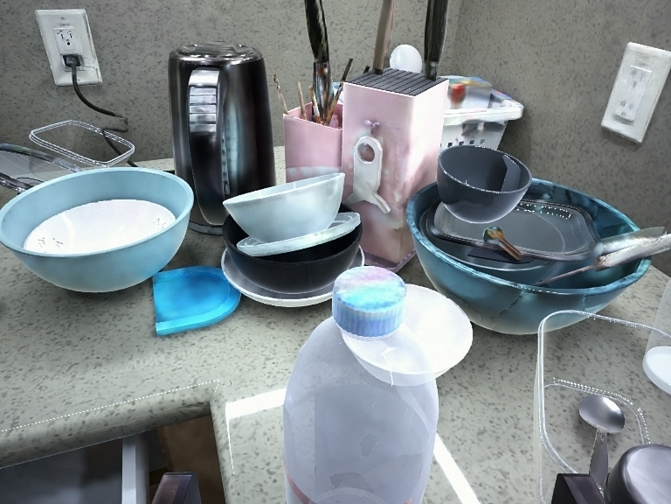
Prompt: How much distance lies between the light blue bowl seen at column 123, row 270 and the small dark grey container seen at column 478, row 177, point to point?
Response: 43.7 centimetres

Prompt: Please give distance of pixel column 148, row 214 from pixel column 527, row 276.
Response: 49.1 centimetres

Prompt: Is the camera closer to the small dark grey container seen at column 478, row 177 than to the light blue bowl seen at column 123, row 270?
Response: No

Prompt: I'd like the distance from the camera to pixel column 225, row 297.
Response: 59.7 centimetres

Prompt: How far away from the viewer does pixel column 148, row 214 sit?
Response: 67.3 centimetres

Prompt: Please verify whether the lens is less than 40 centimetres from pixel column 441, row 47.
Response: No

